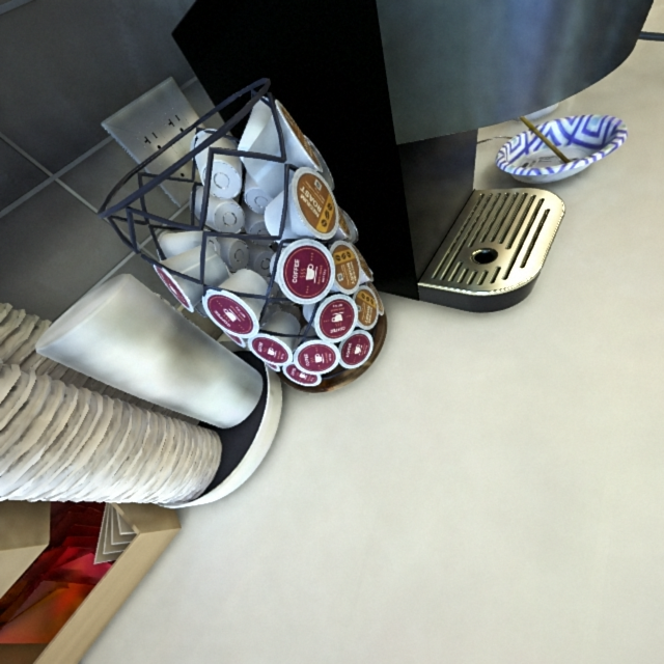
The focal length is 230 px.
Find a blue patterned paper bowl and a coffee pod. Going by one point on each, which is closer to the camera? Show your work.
Blue patterned paper bowl: pixel (581, 136), depth: about 37.4 cm
Coffee pod: pixel (308, 265), depth: about 18.2 cm
Depths: 18.2 < 37.4
Closer: coffee pod
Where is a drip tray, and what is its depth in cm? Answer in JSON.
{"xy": [491, 221], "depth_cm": 32.0}
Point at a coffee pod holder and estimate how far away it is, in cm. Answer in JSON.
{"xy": [185, 257], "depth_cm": 18.6}
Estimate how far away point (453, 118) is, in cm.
15.7
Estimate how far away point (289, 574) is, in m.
0.232
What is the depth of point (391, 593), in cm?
19.9
